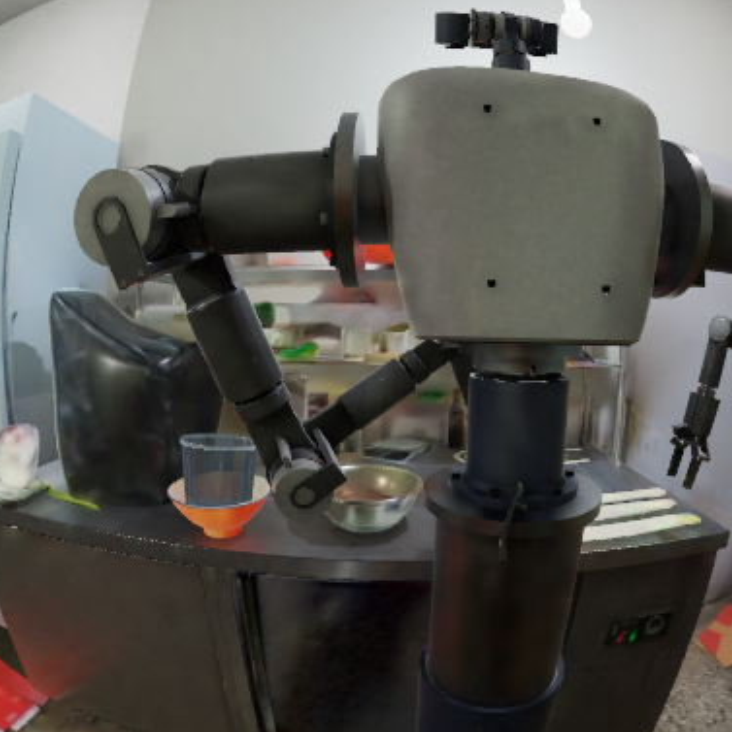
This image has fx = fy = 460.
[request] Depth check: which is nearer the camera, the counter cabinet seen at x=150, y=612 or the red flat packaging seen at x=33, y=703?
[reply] counter cabinet
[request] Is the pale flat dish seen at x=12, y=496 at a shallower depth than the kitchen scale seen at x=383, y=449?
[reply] Yes
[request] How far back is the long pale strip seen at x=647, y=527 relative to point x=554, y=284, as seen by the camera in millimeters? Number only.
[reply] 431
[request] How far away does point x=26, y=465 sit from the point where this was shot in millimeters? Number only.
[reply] 901
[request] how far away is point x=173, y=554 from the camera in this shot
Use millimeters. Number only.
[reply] 772
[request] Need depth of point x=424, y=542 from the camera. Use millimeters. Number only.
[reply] 811
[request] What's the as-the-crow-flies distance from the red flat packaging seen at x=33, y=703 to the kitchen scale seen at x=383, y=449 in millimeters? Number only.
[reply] 1521
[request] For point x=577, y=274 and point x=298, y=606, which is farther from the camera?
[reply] point x=298, y=606
